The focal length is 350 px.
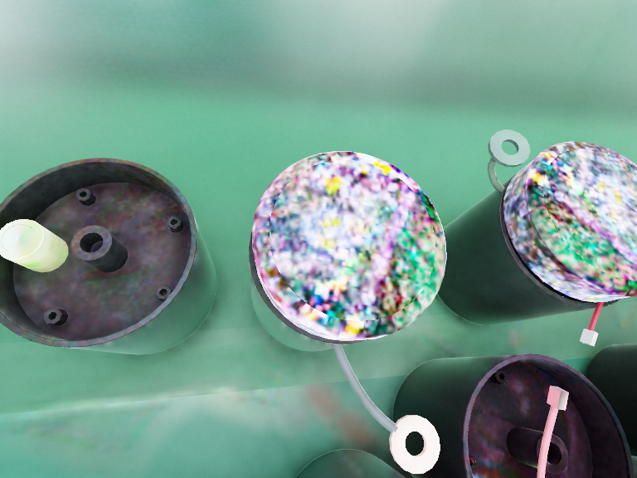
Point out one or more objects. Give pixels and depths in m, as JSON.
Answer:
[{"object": "speckled round disc", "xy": [386, 268], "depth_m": 0.127}]

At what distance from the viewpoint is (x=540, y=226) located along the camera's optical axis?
146mm

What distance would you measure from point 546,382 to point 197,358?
18.2 cm

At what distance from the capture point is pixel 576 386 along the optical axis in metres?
0.159

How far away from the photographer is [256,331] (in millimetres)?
211

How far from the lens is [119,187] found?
0.522ft

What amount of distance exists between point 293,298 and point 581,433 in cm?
15.4

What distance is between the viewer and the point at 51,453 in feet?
0.586

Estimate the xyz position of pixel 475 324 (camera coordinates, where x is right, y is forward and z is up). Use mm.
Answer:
(106, 237, -58)

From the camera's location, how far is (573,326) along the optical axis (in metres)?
0.252

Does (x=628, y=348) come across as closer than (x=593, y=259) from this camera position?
No

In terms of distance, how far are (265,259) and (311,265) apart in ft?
0.052

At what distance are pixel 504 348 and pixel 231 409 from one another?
0.593 ft

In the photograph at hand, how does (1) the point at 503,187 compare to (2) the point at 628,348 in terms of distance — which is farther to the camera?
(2) the point at 628,348

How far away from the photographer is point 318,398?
0.208 metres

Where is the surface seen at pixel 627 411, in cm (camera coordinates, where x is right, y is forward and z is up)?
(17.9, 20.4, -10.0)

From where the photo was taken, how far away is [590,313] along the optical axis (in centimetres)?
25.4

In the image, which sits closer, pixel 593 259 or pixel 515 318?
pixel 593 259
